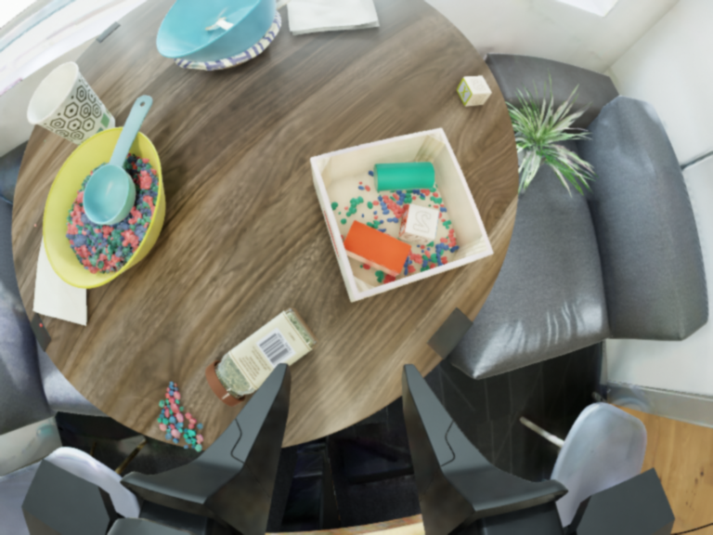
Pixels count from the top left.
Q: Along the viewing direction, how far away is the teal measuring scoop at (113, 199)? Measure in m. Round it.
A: ~0.28 meters
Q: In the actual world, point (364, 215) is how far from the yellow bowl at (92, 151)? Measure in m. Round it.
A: ~0.33 meters
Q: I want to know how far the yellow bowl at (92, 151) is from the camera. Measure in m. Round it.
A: ~0.27 meters
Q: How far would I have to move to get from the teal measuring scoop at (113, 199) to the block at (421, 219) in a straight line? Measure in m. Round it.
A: ~0.33 meters
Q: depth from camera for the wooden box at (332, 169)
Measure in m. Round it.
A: ~0.31 meters
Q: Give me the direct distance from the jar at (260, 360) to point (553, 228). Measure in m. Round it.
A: ~1.11 meters
